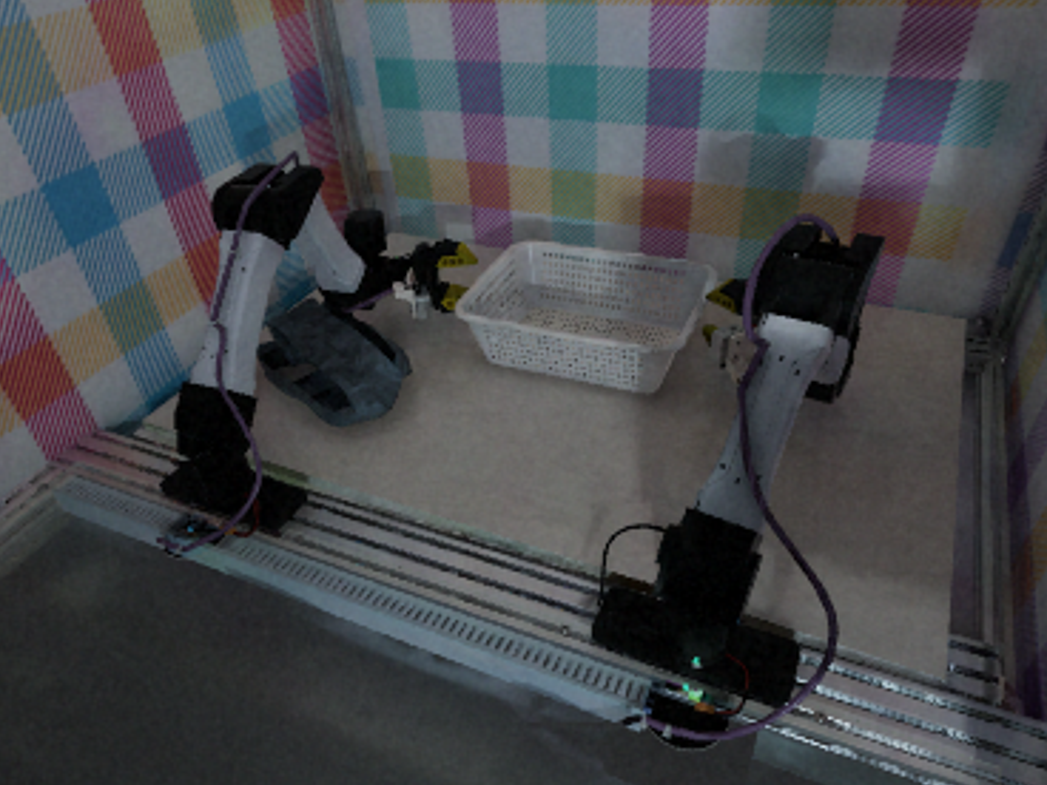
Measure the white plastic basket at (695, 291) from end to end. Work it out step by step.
Actual span ≈ 35.6 cm
Edge pixels: (464, 293), (694, 331)
Span in pixels = √((694 - 464)² + (331 - 293)²) = 233 px
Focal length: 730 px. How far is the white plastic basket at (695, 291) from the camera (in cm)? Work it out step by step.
Depth = focal length · actual span / span in pixels = 730 · 35.6 / 233 = 111.5 cm
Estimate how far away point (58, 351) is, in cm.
103.5
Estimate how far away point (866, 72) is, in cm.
104.9
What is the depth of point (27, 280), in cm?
97.2
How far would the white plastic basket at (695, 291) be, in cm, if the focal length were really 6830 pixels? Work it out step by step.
Depth = focal length · actual span / span in pixels = 6830 · 35.6 / 233 = 1043.6 cm
